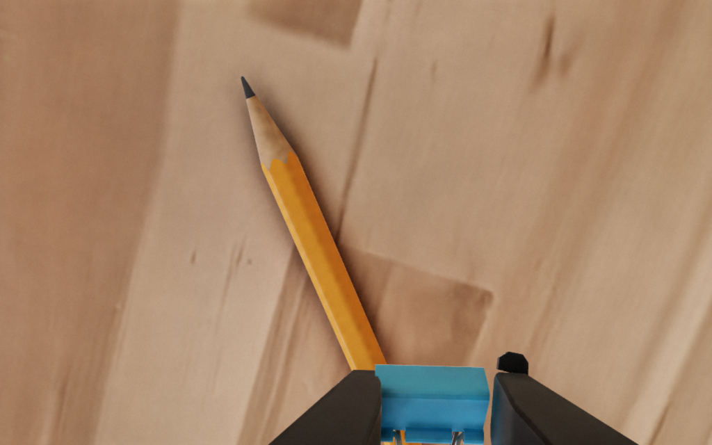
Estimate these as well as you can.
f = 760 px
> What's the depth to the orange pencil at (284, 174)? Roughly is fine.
15 centimetres.
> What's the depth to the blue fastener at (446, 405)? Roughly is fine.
10 centimetres.
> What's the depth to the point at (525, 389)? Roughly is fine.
10 centimetres.
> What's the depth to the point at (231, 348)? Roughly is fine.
17 centimetres.
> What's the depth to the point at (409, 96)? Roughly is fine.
15 centimetres.
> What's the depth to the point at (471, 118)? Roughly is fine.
15 centimetres.
